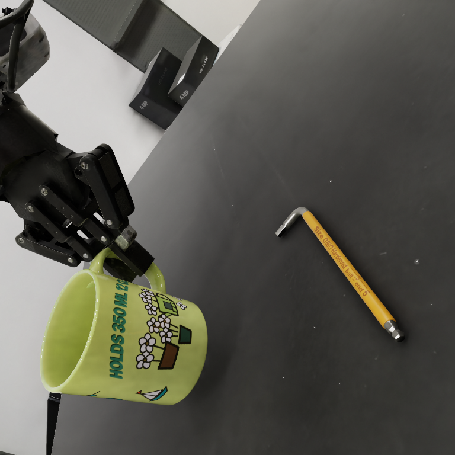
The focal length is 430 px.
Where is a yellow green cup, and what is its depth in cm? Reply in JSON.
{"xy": [128, 362], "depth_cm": 28.8}
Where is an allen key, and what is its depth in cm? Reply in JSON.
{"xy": [341, 260], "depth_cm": 28.7}
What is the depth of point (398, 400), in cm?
21.8
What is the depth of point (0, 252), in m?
1.11
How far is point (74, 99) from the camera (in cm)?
130.7
